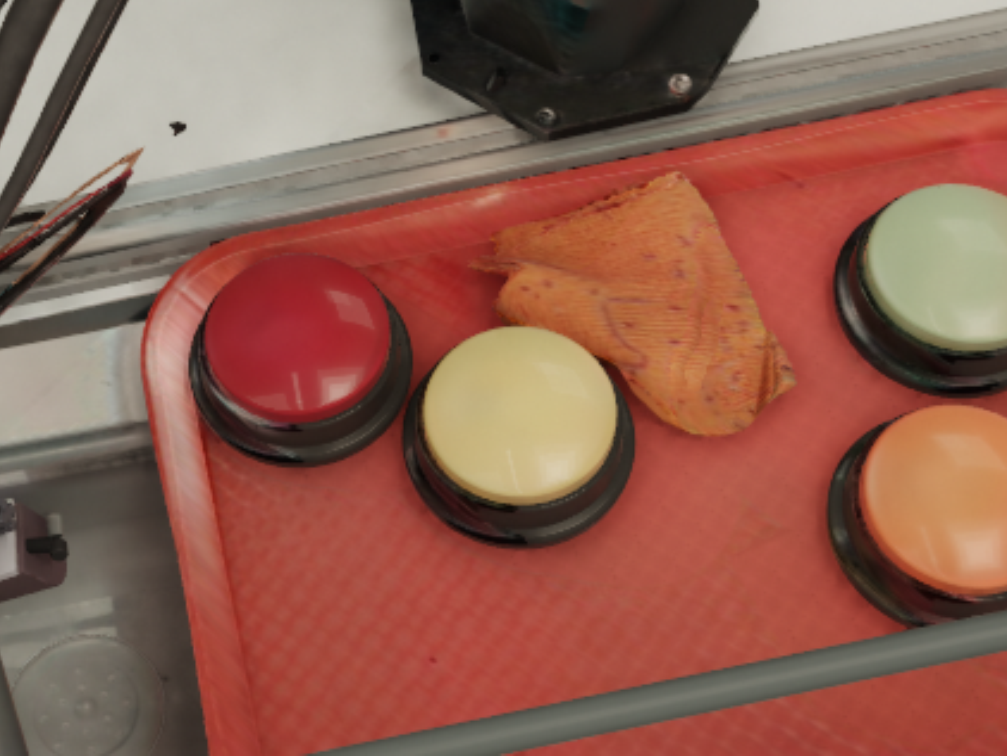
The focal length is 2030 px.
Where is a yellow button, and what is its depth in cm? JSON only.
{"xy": [533, 418], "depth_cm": 74.0}
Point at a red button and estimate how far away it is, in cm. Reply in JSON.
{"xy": [311, 399], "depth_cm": 75.8}
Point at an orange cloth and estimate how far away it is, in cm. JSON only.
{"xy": [717, 354], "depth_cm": 78.7}
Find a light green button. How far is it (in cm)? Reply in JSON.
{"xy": [912, 304], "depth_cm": 76.0}
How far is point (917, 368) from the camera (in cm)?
77.2
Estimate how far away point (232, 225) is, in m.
0.82
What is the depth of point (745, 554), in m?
0.75
